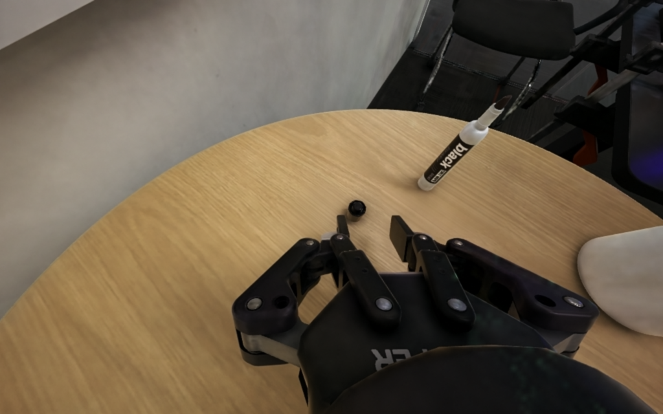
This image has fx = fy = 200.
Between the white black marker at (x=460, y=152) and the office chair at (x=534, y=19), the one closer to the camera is the white black marker.
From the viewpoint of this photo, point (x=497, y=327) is 7cm away.
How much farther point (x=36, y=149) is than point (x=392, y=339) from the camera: 11cm.
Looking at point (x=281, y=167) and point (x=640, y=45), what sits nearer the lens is point (x=281, y=167).
